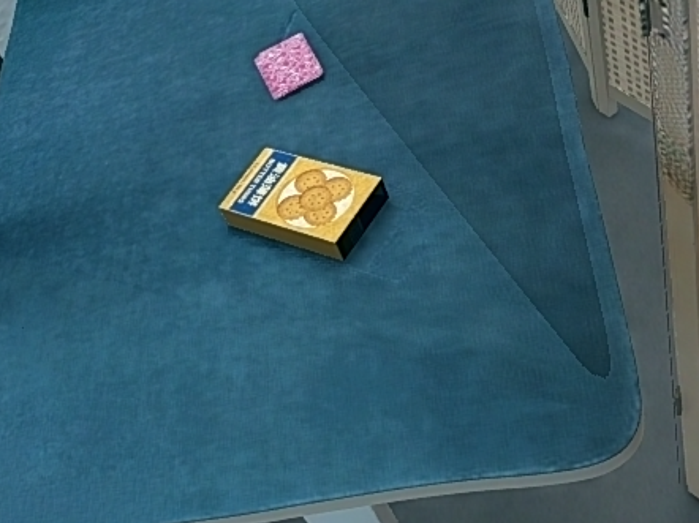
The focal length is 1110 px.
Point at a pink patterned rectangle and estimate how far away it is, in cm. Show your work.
Pixel: (298, 68)
Edges: (267, 74), (312, 52)
Apparent size = sqrt((312 - 267)**2 + (74 - 52)**2) = 50 px
Physical size ~ 5.7 cm
Depth = focal length * physical size / apparent size = 1110 * 5.7 / 50 = 126.5 cm
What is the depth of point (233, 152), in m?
1.227
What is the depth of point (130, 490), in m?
1.016
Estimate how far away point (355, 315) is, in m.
1.034
